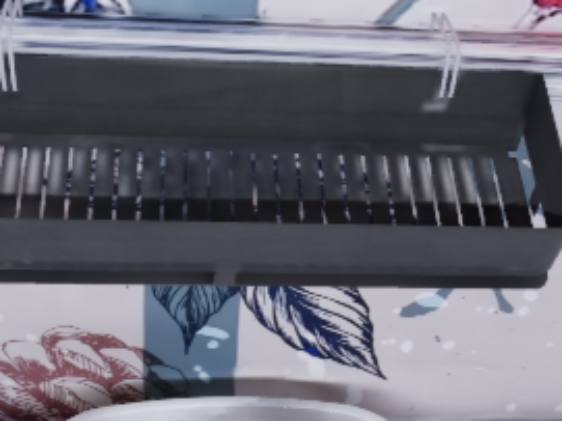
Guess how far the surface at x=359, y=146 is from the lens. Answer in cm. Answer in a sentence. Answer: The surface at x=359, y=146 sits about 57.4 centimeters away.
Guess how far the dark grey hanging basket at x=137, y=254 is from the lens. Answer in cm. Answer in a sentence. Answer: The dark grey hanging basket at x=137, y=254 sits about 48.0 centimeters away.
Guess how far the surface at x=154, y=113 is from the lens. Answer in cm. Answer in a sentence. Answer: The surface at x=154, y=113 sits about 54.5 centimeters away.
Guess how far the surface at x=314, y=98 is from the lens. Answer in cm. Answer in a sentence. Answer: The surface at x=314, y=98 sits about 54.9 centimeters away.
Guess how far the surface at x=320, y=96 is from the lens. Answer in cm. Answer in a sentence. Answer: The surface at x=320, y=96 sits about 54.9 centimeters away.
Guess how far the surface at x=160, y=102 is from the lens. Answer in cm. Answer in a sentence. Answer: The surface at x=160, y=102 sits about 54.0 centimeters away.
